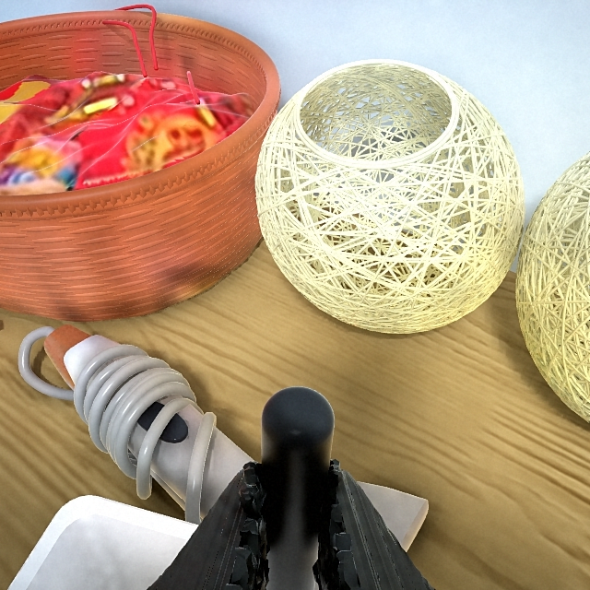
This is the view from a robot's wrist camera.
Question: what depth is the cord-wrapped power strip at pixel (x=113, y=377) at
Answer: ~25.2 centimetres

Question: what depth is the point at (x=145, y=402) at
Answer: ~24.4 centimetres

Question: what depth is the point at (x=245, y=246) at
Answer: ~37.0 centimetres

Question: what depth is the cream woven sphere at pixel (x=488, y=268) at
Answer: ~27.2 centimetres

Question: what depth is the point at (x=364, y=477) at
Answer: ~26.5 centimetres

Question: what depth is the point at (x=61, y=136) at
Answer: ~36.5 centimetres

